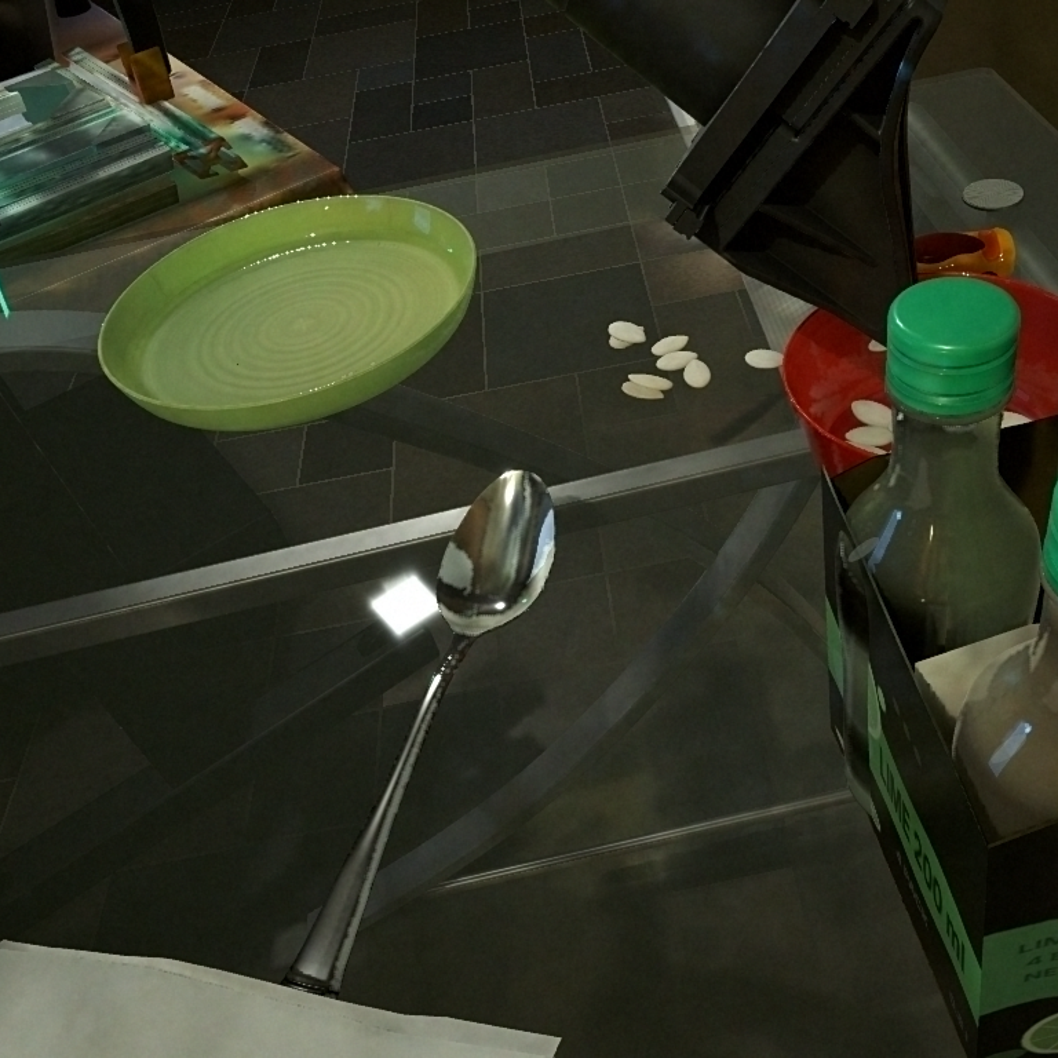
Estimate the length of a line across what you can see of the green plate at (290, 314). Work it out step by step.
Real span ~ 18.7 cm
Edge pixels: (106, 376), (476, 252)
Span in the image = sqrt((476 - 106)**2 + (376 - 252)**2) = 390 px
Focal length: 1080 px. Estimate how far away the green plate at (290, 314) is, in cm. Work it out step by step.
Depth = focal length * real span / span in the image = 1080 * 18.7 / 390 = 51.8 cm
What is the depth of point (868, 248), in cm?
36.0
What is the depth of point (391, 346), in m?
0.523
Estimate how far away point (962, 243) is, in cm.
50.0
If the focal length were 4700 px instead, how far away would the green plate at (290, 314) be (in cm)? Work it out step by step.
Depth = focal length * real span / span in the image = 4700 * 18.7 / 390 = 225.4 cm
